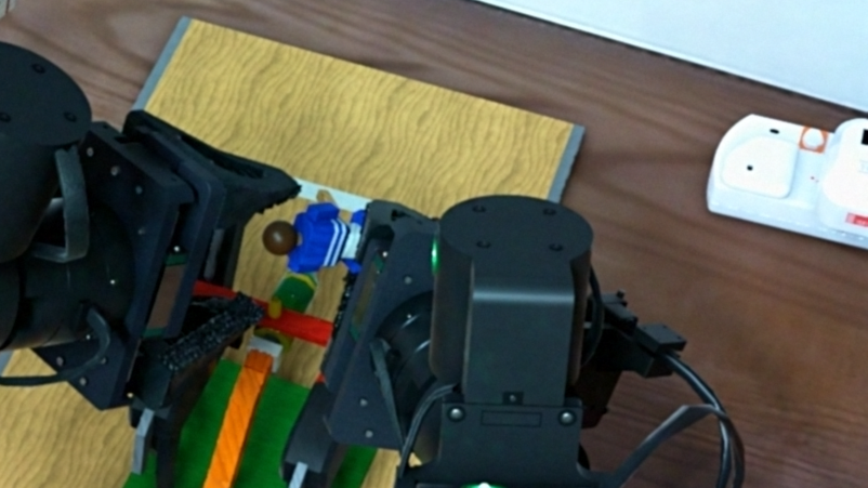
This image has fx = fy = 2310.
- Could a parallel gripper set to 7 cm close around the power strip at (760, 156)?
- yes
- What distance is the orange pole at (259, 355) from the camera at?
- 113 cm
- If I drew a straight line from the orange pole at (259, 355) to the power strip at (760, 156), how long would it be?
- 35 cm
